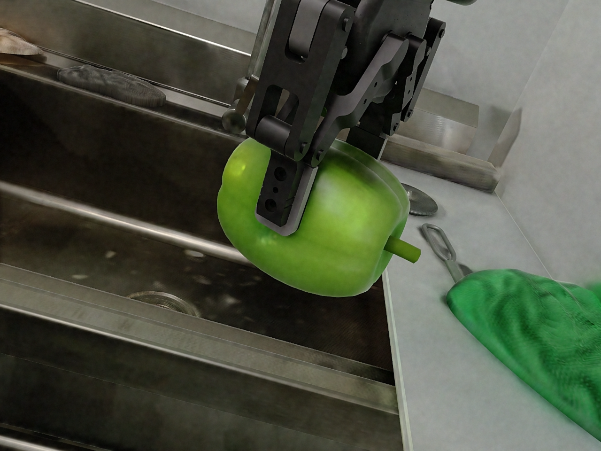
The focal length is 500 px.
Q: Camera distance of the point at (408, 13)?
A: 23 centimeters
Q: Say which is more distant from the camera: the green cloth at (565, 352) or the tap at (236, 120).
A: The tap
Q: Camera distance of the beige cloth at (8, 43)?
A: 77 centimeters
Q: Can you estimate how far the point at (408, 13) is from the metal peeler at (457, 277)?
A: 36 centimeters
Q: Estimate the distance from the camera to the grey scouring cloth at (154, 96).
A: 80 centimeters
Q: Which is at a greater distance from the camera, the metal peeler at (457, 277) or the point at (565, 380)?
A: The metal peeler at (457, 277)
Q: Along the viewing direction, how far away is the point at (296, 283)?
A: 26 centimeters
